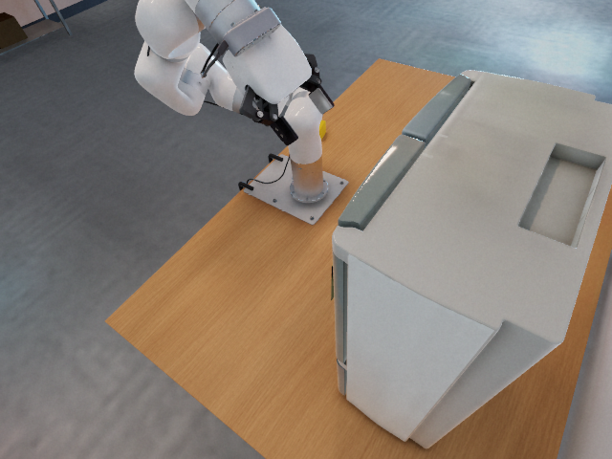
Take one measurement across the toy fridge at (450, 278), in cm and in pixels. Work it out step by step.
Real size ≈ 62.9 cm
Opposite edges: (401, 439), (512, 77)
Apparent size = √((512 - 401)² + (439 - 77)²) = 379 px
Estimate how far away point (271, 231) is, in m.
1.104
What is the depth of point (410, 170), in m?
0.410
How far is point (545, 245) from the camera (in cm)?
33.3
